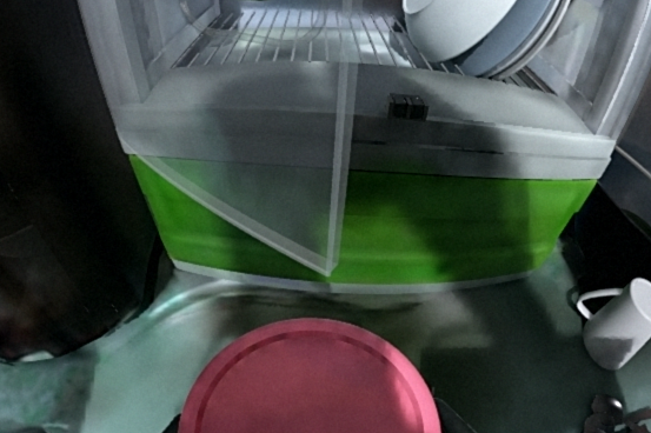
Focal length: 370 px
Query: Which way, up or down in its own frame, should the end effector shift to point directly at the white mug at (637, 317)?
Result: down
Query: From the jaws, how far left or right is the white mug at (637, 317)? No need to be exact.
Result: 15 inches right
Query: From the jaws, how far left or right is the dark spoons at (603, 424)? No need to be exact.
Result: 13 inches right
